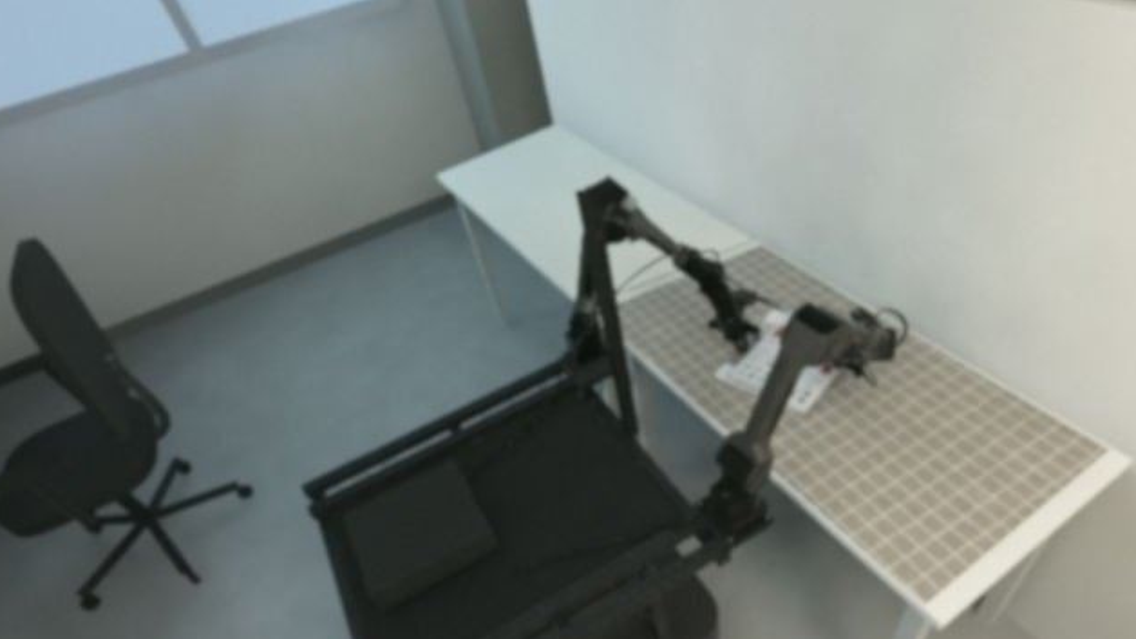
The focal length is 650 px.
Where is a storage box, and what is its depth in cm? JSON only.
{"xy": [445, 525], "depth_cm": 136.2}
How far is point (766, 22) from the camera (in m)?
1.528
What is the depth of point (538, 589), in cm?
131.1
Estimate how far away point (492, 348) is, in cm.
297.0
